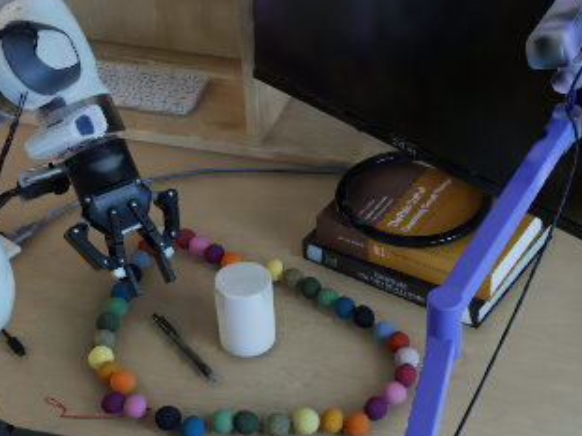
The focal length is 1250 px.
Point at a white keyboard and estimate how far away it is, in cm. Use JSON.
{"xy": [135, 79], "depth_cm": 188.9}
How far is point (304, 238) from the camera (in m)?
1.58
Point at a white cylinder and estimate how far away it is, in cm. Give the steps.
Pixel: (242, 320)
Edge pixels: (239, 262), (251, 355)
Size in the image = sqrt((251 - 239)^2 + (355 - 262)^2) = 94 px
True size ≈ 10.9 cm
Distance from the camera = focal length * true size / size in the image = 1250 * 10.9 / 94 = 144.9 cm
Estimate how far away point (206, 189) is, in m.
1.71
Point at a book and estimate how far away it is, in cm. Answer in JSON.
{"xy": [384, 281], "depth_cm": 153.7}
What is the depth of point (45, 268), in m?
1.57
